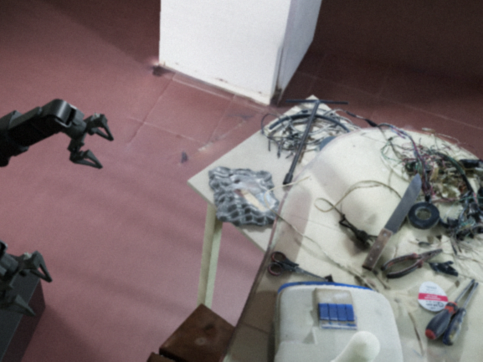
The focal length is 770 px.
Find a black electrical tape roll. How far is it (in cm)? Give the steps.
Pixel: (433, 208)
Endpoints: (410, 209), (437, 222)
Apparent size = sqrt((437 - 410)^2 + (222 - 209)^2) = 30 px
Physical size: about 7.1 cm
Distance from the camera = focal length * physical size / apparent size = 770 * 7.1 / 30 = 182.2 cm
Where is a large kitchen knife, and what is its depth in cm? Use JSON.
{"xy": [379, 247], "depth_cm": 181.4}
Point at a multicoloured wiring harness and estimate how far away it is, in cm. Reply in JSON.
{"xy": [414, 163], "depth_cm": 197.8}
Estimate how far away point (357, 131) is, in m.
2.08
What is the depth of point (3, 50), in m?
3.90
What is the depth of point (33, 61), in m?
3.85
